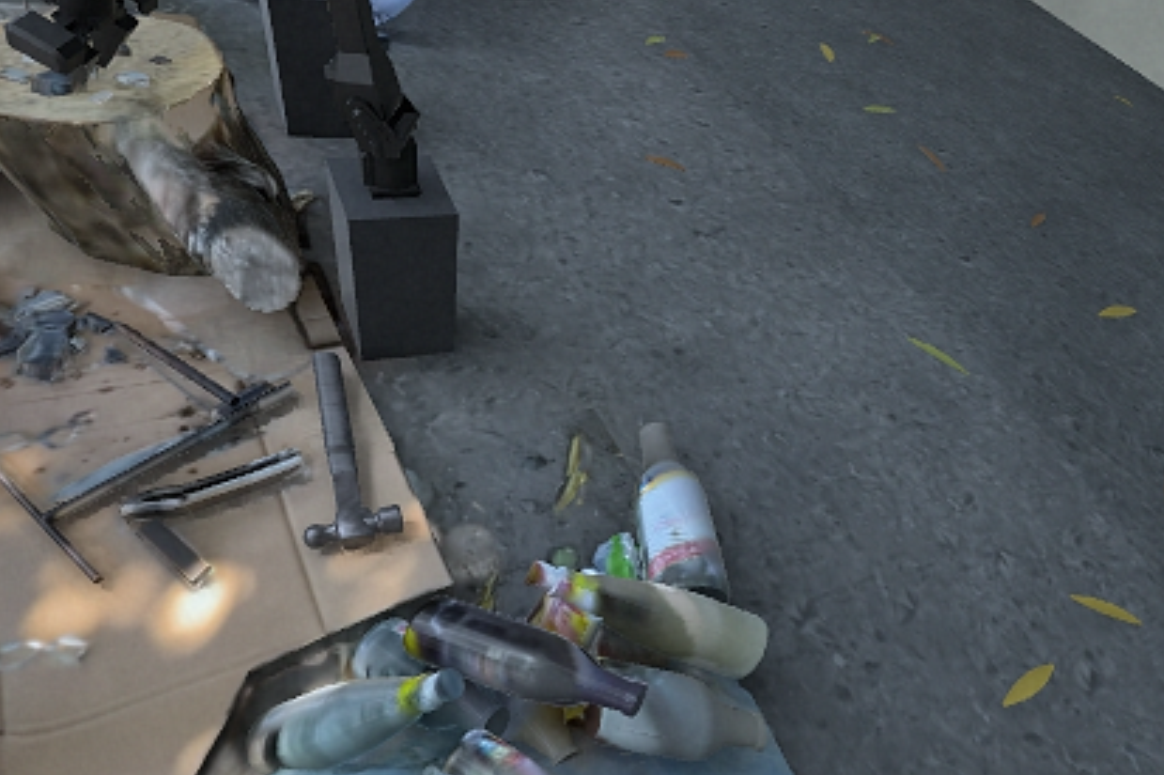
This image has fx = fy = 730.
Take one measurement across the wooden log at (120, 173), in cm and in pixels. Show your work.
Actual size ≈ 36.7 cm
Edge pixels: (93, 259), (170, 20)
Size in pixels = √((170 − 93)² + (259 − 20)²) = 251 px
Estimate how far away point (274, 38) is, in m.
1.259
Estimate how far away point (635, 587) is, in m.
0.804
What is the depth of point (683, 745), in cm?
75.5
